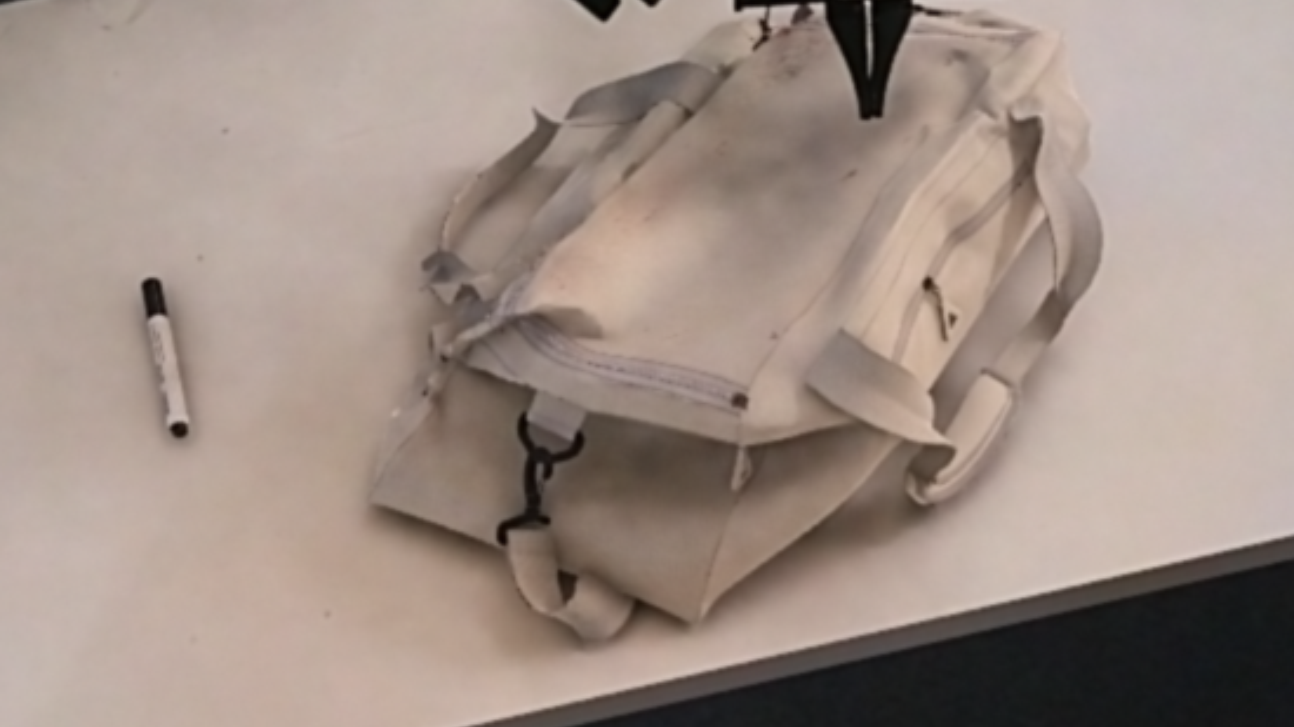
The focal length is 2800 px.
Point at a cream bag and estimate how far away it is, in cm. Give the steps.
Location: (709, 248)
Edges: (376, 474), (1091, 148)
Span in pixels = sqrt((1091 - 376)**2 + (474 - 148)**2) = 786 px
True span ~ 50.1 cm
Depth = focal length * true span / span in pixels = 2800 * 50.1 / 786 = 178.5 cm
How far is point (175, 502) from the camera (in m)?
1.81
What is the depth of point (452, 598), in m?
1.74
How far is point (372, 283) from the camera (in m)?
1.90
